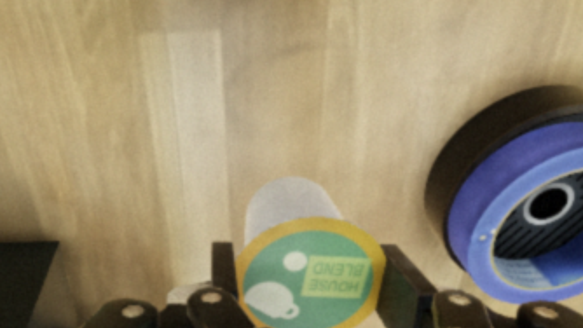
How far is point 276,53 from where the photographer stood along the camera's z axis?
258mm

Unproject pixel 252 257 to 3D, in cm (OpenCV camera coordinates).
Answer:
(-1.3, 2.9, 14.8)

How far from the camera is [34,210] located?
0.27 metres

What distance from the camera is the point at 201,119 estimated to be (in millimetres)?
267

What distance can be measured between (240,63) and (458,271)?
8.41 inches

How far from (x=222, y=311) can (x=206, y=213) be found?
0.19 metres

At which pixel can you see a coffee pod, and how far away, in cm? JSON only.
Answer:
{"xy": [332, 271], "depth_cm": 15.4}

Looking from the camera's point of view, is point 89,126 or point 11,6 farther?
point 89,126

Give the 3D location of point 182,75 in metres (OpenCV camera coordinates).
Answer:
(-0.058, -0.045, 0.254)

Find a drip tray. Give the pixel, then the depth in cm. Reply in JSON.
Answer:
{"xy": [496, 126], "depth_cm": 27.5}

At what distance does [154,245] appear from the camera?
0.30 metres

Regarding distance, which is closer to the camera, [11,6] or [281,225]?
[281,225]

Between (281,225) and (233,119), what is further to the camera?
(233,119)

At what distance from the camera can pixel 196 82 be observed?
0.843ft

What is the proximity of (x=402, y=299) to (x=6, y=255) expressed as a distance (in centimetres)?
23.5

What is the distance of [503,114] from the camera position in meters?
0.28

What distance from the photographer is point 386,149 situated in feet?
0.97

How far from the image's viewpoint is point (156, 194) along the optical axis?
0.28 m

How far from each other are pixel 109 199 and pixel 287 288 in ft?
0.54

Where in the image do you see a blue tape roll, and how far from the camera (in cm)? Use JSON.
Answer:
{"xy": [568, 152], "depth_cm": 24.7}
